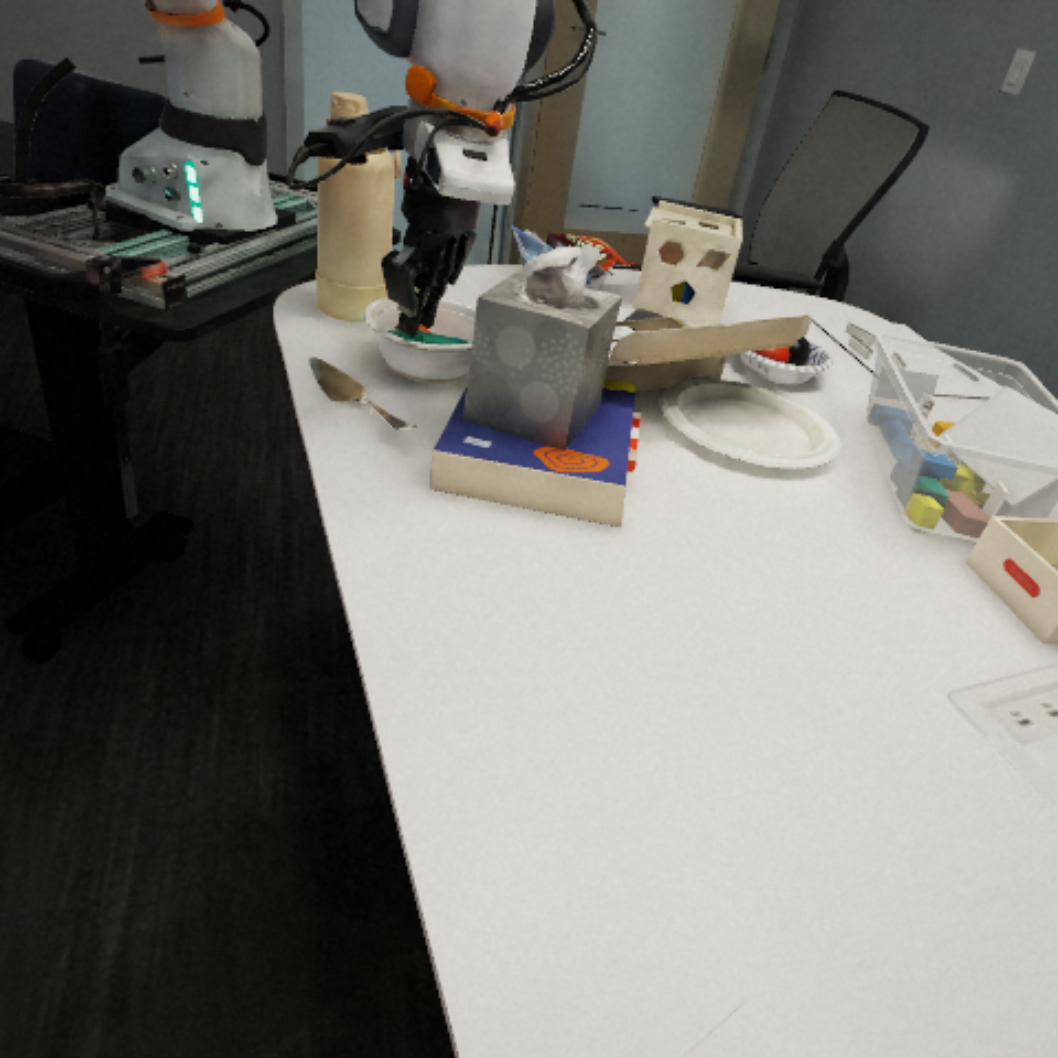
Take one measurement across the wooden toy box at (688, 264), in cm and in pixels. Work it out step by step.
True size ≈ 13.5 cm
Edge pixels: (645, 254), (731, 274)
Apparent size = sqrt((731 - 645)^2 + (274 - 254)^2) = 88 px
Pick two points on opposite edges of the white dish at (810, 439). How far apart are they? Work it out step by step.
True size ≈ 22.5 cm
Edge pixels: (661, 393), (837, 452)
Apparent size = sqrt((837 - 661)^2 + (452 - 393)^2) = 186 px
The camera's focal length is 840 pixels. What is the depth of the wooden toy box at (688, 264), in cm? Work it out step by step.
Depth = focal length * true size / apparent size = 840 * 13.5 / 88 = 128.9 cm
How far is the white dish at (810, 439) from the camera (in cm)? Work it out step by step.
Depth = focal length * true size / apparent size = 840 * 22.5 / 186 = 101.6 cm
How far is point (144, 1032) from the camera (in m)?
1.062
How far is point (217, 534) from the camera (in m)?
1.892
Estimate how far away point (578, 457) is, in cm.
81.2
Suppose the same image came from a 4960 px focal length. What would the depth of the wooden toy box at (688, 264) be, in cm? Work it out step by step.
Depth = focal length * true size / apparent size = 4960 * 13.5 / 88 = 760.9 cm
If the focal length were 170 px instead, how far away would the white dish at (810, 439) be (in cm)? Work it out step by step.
Depth = focal length * true size / apparent size = 170 * 22.5 / 186 = 20.6 cm
